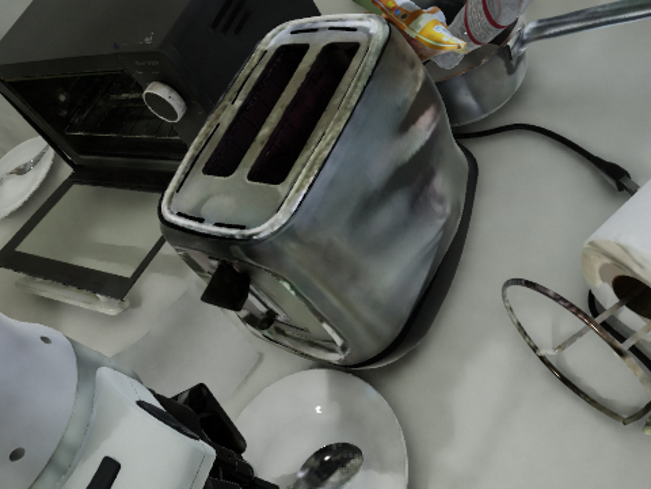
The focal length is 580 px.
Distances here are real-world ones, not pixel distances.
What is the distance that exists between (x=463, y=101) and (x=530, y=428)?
0.989 feet

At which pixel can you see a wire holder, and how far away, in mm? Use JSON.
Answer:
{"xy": [609, 340], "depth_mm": 305}

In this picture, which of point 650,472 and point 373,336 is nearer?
point 650,472

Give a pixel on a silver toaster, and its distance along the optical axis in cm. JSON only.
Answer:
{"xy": [360, 237], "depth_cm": 41.2}

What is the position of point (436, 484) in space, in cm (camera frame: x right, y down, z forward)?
(8.1, 17.5, 42.4)

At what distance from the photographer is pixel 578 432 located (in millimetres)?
398

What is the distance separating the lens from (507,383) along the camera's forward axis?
1.435 ft

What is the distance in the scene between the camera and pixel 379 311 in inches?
17.48

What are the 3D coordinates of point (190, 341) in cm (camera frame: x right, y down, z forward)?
(-14.0, 10.1, 60.6)

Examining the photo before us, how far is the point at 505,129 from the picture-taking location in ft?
1.836

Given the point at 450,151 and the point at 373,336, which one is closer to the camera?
the point at 373,336

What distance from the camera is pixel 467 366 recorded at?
45.9 centimetres

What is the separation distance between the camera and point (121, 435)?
0.806 feet

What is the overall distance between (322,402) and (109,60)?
15.46 inches

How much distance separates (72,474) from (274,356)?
312 millimetres

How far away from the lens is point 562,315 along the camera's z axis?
44.5 cm

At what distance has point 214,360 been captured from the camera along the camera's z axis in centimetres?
57.9

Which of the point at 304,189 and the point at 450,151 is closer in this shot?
the point at 304,189

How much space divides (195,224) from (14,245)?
48.2 cm
